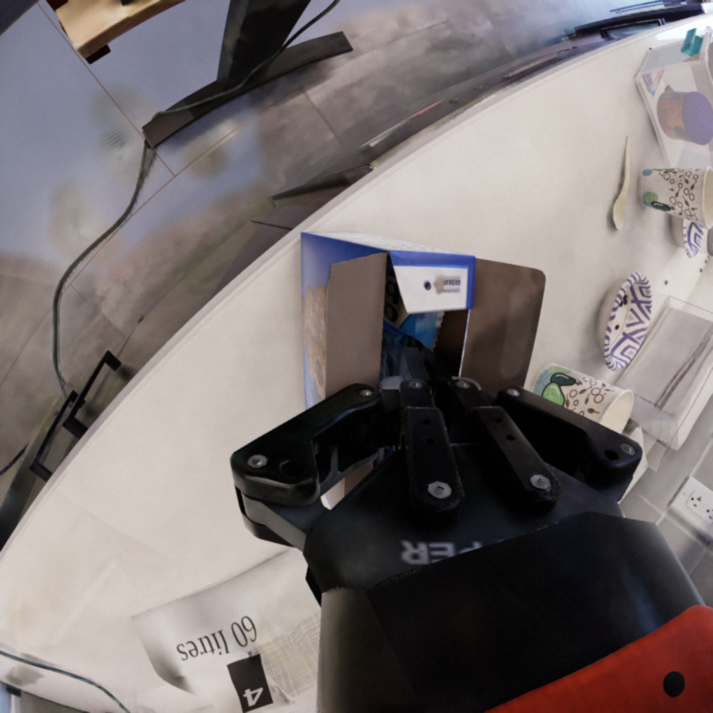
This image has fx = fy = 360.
Which is nearer to us in this shot, the paper cup near (661, 189) or the patterned paper bowl near (638, 323)?
Answer: the paper cup
How far off is the beige utensil near (619, 215) from whoever took this picture, in mm?
Answer: ~365 millimetres
Measure the patterned paper bowl near (638, 323) to the paper cup near (661, 189), straight line. (in mm)
Answer: ~213 millimetres
Which is more close to camera, the point at (183, 124) or the point at (245, 282)?
Answer: the point at (245, 282)
What's the depth of the point at (419, 516) in this frame, in mm?
Answer: ~71 millimetres
Estimate depth: the point at (414, 546). (in mm)
Answer: ~66 millimetres
Find the real distance, not the image one, between the point at (183, 124) and the beige utensil near (619, 215). (in mm)
Answer: ~962 millimetres
